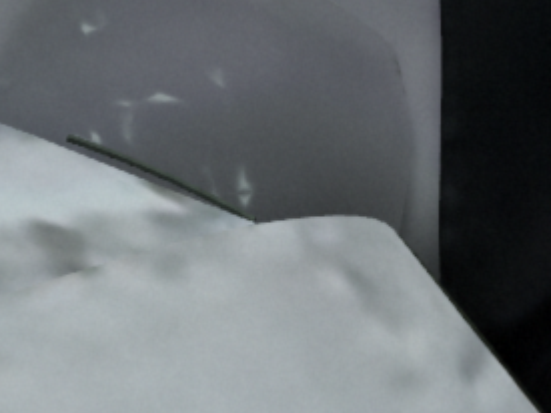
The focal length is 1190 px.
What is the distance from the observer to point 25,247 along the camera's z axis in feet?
0.796

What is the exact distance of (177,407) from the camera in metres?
0.233

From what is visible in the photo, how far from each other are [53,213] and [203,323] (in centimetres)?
4.0

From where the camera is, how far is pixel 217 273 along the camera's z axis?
0.251m

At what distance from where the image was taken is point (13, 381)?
0.225m

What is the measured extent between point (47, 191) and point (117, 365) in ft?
0.145

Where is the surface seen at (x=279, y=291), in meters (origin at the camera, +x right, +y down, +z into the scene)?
(0.001, 0.018, 0.253)

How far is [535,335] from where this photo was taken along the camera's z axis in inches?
12.19

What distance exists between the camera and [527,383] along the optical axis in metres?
0.309

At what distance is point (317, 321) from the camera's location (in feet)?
0.830

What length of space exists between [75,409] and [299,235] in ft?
0.215

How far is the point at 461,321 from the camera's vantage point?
286 millimetres

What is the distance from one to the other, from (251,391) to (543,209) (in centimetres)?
12.7

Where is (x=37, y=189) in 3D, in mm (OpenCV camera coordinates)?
(-51, -4, 254)

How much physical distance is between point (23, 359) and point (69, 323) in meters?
0.012

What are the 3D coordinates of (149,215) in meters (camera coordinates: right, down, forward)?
(-0.027, 0.002, 0.257)

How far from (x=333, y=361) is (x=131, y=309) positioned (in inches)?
1.72

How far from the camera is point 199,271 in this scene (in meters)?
0.249
